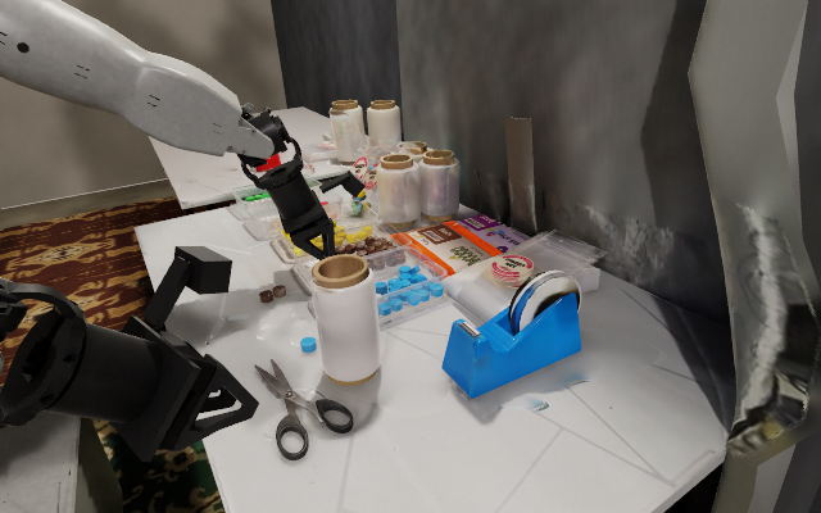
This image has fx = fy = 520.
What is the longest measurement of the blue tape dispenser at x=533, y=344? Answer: 17.4 cm.
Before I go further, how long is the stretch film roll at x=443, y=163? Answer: 13.7 cm.
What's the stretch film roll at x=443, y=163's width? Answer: 7.2 cm.
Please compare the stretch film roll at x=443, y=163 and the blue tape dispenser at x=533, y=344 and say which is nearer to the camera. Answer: The blue tape dispenser.
